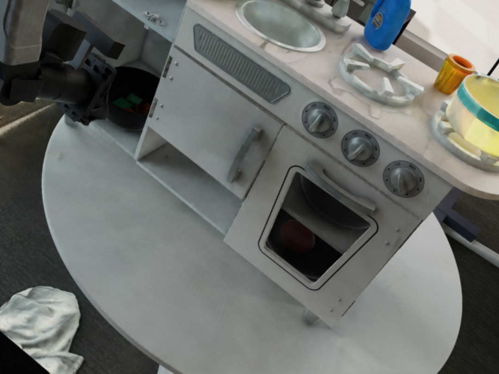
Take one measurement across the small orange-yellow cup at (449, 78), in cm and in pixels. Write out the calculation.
Real size: about 6.9 cm
Edges: (439, 91), (465, 58)
Apparent size = sqrt((465 - 439)^2 + (91 - 58)^2) = 42 px
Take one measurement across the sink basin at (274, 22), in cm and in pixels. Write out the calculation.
Real size: about 16.6 cm
Edges: (236, 3), (324, 47)
Apparent size = sqrt((324 - 236)^2 + (47 - 3)^2) = 98 px
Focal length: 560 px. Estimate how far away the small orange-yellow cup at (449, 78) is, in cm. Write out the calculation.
Distance from the camera = focal length * real size / apparent size = 560 * 6.9 / 42 = 92.0 cm
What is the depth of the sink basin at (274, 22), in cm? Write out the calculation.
Distance from the camera = focal length * real size / apparent size = 560 * 16.6 / 98 = 94.9 cm
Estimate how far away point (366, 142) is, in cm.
82.6
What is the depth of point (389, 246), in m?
0.871
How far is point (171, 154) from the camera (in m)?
1.197
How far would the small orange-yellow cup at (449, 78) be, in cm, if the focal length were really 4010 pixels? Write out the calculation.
Distance from the camera = focal length * real size / apparent size = 4010 * 6.9 / 42 = 658.8 cm
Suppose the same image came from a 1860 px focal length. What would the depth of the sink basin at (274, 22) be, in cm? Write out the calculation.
Distance from the camera = focal length * real size / apparent size = 1860 * 16.6 / 98 = 315.1 cm
